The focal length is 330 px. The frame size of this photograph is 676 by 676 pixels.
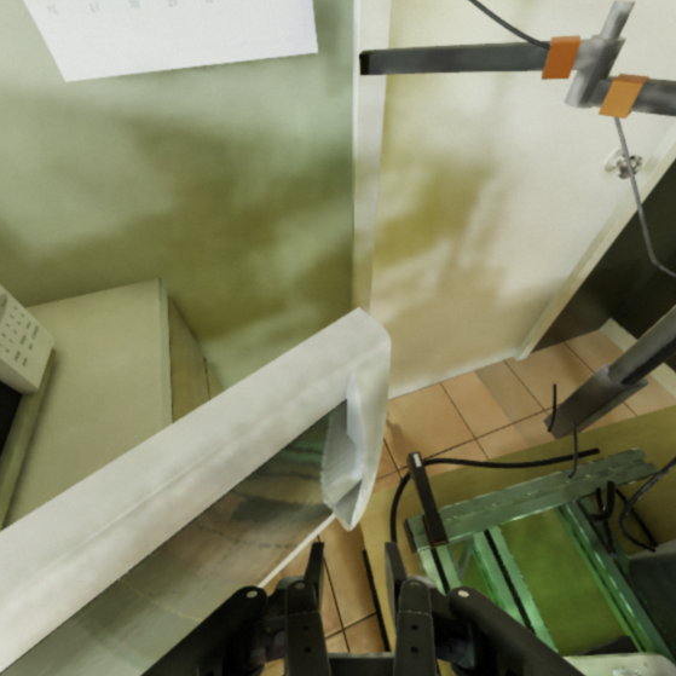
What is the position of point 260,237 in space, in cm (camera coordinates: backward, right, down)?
(-63.6, -14.9, -19.8)

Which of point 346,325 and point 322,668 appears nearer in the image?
point 322,668

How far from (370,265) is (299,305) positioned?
20.0 centimetres

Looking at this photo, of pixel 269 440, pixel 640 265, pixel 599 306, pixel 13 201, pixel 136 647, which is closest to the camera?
pixel 269 440

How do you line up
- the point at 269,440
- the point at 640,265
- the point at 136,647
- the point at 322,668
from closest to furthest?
1. the point at 322,668
2. the point at 269,440
3. the point at 136,647
4. the point at 640,265

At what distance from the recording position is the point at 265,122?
0.490 metres

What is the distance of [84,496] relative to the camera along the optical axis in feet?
0.360

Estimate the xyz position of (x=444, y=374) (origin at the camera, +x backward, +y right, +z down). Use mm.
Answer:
(-1484, 487, 159)

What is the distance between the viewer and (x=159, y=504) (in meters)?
0.114

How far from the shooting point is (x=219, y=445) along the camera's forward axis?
0.394 feet

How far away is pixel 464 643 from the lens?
12.6 cm

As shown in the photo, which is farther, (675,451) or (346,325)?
(675,451)

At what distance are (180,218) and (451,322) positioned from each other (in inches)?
35.87

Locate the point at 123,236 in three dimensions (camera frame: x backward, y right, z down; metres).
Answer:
(-0.553, -0.356, -0.172)

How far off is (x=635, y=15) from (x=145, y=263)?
3.247ft

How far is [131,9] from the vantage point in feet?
1.155

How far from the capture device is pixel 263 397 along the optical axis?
0.425 ft

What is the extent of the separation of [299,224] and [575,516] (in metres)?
0.653

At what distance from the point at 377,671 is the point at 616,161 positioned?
111.8 cm

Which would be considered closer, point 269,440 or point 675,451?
point 269,440

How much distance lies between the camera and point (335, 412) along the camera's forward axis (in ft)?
0.552

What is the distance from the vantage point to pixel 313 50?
0.420 meters

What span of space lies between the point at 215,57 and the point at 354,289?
0.513 m
